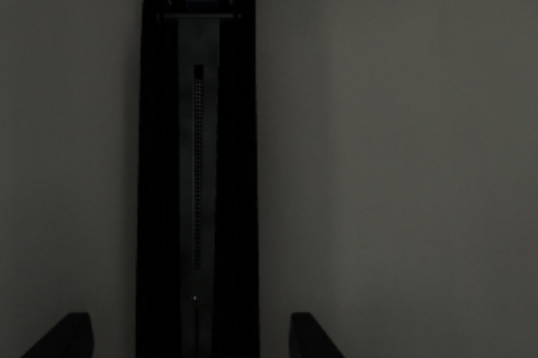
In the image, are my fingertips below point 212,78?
Yes.

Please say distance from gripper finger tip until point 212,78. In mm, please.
It measures 56 mm.

